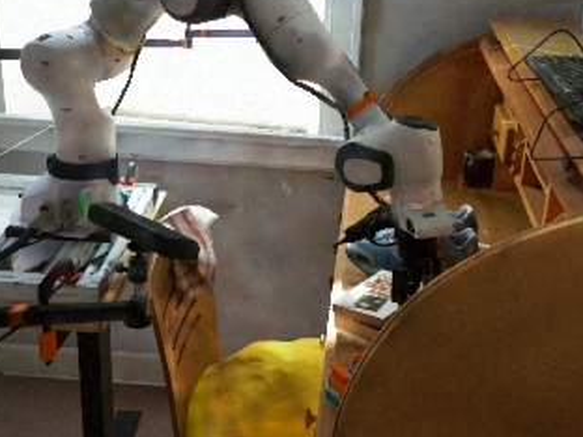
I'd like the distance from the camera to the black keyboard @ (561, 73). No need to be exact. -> The black keyboard @ (561, 73) sits about 1.5 m away.
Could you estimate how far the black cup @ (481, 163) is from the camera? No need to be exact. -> The depth is 2.2 m.
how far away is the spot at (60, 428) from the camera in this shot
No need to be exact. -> Maybe 2.5 m.
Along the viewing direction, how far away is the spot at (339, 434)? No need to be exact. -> 1.2 m or so.
